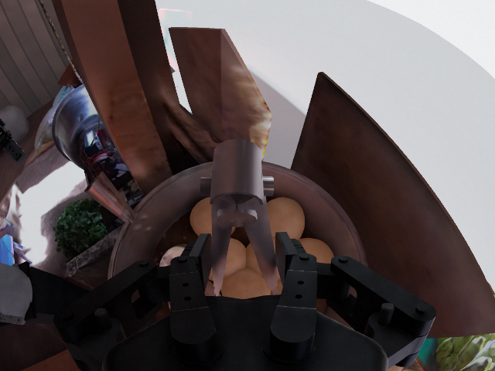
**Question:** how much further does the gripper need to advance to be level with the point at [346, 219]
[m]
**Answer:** 0.188 m

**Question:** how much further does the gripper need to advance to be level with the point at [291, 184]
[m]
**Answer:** 0.249 m

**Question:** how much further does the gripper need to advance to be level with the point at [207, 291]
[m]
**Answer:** 0.144 m

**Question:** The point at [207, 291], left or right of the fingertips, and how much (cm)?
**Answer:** 5.1 cm to the left

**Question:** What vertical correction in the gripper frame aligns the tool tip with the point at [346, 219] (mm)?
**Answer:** 43 mm down

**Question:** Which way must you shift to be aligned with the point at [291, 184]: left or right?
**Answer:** Right

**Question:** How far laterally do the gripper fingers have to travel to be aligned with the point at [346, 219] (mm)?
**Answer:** 156 mm to the right

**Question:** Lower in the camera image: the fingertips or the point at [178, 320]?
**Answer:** The point at [178, 320]

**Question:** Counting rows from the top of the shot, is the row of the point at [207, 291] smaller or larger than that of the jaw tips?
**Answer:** Larger

